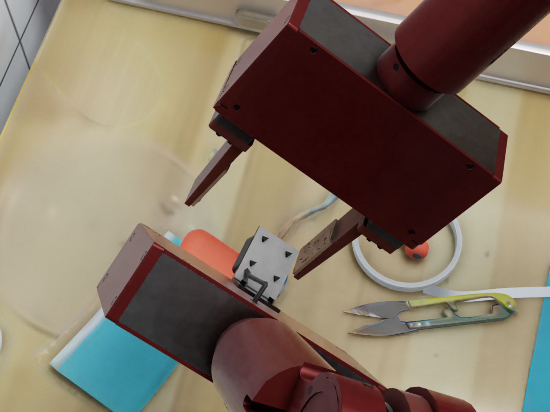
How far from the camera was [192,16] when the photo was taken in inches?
37.55

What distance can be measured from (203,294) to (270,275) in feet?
0.26

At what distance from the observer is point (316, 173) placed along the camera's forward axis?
592mm

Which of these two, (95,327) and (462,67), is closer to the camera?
(462,67)

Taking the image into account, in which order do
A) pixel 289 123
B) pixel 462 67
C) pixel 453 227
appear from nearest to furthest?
pixel 462 67 → pixel 289 123 → pixel 453 227

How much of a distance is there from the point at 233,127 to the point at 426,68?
117mm

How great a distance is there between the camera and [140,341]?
0.81 m

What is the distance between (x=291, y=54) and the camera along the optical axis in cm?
54.4

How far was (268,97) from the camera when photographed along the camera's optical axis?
0.56 meters

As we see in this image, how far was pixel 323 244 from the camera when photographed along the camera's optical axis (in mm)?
644

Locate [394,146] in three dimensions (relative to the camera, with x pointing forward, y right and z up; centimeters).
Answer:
(56.6, 6.3, 3.2)

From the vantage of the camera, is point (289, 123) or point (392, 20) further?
point (392, 20)

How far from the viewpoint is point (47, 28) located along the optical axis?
1061 millimetres

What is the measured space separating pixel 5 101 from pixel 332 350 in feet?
1.80

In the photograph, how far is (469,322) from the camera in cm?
82.0

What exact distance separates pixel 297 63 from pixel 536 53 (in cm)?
39.4

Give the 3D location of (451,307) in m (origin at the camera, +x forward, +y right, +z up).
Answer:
(0.824, 0.136, -0.078)
